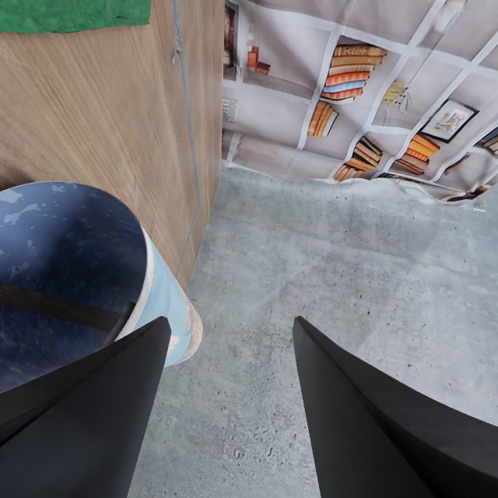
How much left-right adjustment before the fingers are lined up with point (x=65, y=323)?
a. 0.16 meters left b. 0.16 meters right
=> a
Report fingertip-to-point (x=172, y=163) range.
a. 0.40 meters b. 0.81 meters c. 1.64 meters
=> a
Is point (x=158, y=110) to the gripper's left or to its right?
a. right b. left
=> b
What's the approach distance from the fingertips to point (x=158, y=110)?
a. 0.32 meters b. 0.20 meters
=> a
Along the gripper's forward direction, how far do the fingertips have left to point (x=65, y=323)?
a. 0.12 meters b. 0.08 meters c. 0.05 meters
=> b
